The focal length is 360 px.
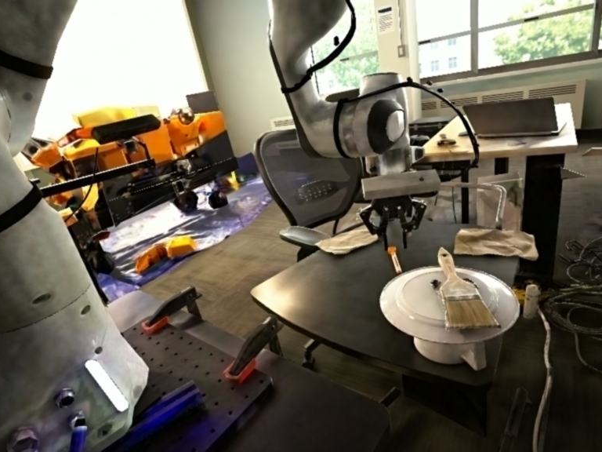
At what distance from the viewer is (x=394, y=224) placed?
0.993 metres

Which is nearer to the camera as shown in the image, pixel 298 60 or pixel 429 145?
pixel 298 60

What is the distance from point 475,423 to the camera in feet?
3.395

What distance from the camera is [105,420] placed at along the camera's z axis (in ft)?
1.258

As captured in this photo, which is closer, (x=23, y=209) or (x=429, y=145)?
(x=23, y=209)

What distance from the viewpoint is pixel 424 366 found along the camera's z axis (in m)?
0.524

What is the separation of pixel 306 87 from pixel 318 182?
1.043 meters

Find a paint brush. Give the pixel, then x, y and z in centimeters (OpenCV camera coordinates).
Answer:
[455, 307], at (20.6, 10.8, 47.2)

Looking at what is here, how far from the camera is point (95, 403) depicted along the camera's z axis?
0.375 metres

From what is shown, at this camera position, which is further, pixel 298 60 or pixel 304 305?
pixel 304 305

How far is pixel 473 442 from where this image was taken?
1097 millimetres

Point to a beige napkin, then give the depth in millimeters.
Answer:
(520, 246), 759 millimeters

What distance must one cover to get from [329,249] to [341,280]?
0.147 metres

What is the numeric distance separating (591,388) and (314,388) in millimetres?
1266

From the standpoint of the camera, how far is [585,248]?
73.94 inches

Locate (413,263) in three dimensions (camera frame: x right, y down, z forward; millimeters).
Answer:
(251, 82, 790)

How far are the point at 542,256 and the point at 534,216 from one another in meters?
0.202

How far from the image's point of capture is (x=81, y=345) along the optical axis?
0.367 metres

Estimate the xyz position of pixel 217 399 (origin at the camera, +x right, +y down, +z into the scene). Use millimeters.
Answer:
(-100, 208, 432)
